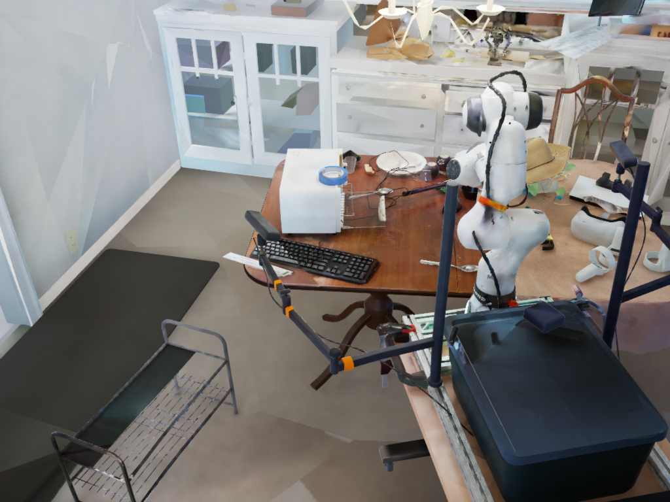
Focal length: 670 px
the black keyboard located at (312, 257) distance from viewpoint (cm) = 241
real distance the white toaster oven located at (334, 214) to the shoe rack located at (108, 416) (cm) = 111
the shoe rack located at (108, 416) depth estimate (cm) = 247
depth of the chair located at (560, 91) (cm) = 346
